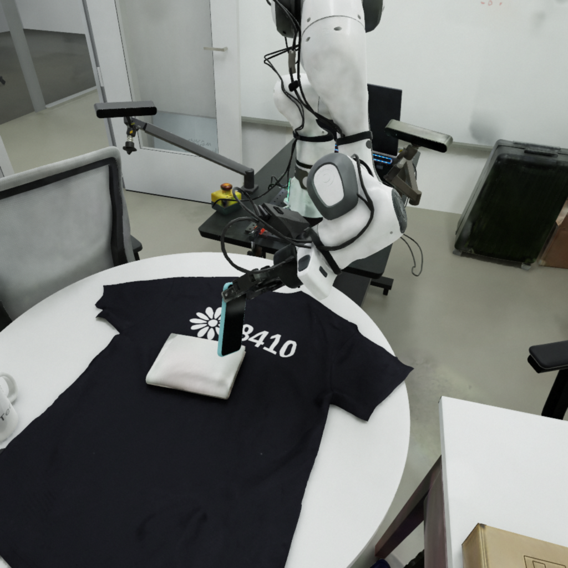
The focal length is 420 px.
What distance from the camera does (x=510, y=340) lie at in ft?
6.737

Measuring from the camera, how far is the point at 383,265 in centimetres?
120.0

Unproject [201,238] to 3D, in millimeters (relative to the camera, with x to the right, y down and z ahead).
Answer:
(-529, -292, 2669)

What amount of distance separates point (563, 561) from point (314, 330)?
0.586 m

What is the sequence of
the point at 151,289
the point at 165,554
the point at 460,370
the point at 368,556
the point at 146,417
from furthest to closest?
the point at 460,370
the point at 368,556
the point at 151,289
the point at 146,417
the point at 165,554

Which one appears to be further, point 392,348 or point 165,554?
point 392,348

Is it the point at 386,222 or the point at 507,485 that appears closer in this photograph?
the point at 386,222

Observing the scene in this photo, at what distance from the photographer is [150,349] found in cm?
92.1

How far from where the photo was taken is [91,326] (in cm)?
97.5

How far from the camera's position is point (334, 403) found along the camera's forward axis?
2.707 feet

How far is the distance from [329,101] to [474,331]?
1.698 m

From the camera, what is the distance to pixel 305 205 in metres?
1.277

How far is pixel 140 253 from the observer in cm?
251.1

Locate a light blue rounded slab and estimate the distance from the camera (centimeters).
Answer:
[230, 341], 80.9 centimeters

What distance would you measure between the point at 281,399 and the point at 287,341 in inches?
6.26

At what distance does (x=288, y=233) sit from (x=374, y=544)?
111.8 centimetres

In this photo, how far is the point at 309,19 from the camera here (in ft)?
2.282

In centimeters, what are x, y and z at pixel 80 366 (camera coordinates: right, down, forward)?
(-43.0, 17.4, 88.2)

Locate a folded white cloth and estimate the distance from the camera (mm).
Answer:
(176, 360), 860 mm
